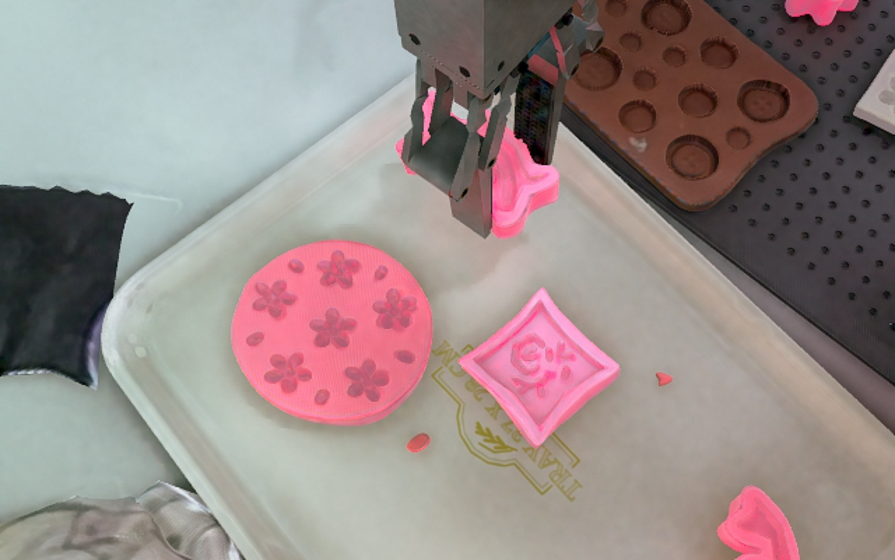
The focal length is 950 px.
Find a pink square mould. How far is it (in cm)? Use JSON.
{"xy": [551, 374], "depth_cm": 48.8}
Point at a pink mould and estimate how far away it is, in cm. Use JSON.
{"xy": [758, 514], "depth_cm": 44.8}
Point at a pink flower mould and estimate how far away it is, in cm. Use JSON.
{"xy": [367, 346], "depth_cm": 49.4}
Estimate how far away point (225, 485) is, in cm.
47.6
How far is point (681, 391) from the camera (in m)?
0.493
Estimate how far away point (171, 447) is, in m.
0.479
